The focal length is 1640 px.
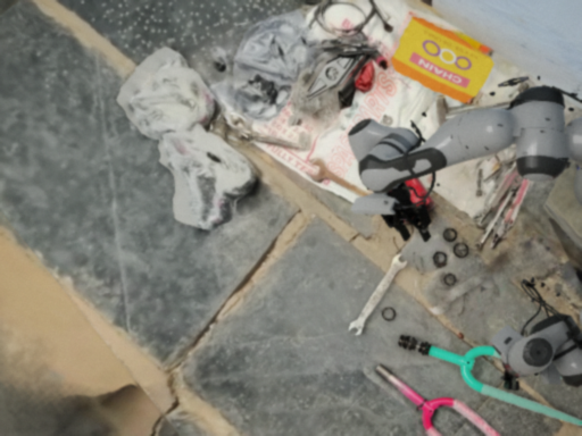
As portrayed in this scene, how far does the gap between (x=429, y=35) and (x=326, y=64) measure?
29.3 cm

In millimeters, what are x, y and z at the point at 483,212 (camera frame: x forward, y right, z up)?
(4459, 525, 14)

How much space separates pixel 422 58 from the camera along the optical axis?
4.510 m

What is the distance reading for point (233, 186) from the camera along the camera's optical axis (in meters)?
4.472

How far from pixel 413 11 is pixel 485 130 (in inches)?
38.80

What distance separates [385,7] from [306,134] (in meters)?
0.422

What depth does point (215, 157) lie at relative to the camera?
4.506 meters

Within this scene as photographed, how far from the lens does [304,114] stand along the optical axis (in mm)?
4546

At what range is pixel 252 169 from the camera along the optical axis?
451.4 cm

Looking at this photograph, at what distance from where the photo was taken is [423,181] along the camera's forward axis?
4496mm

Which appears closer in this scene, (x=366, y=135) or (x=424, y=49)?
(x=366, y=135)

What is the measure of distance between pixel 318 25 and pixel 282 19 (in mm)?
103

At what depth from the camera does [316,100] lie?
179.07 inches

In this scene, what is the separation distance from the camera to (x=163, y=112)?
452.6 centimetres

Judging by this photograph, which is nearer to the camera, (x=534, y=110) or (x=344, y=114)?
(x=534, y=110)

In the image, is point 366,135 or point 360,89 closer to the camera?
point 366,135

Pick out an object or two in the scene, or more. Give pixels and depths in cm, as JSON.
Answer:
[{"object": "teal bicycle fork", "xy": [516, 400], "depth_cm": 435.1}, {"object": "rusty brown wrench", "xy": [333, 177], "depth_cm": 450.8}, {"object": "pink bicycle fork", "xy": [471, 413], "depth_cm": 437.4}]

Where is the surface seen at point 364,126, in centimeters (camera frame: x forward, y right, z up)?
(395.2, 17.7, 22.1)
